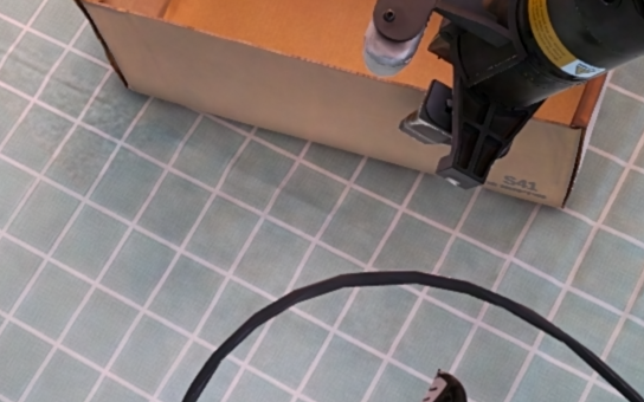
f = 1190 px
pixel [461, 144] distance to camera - 60 centimetres
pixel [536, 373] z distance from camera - 74 centimetres
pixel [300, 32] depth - 84 centimetres
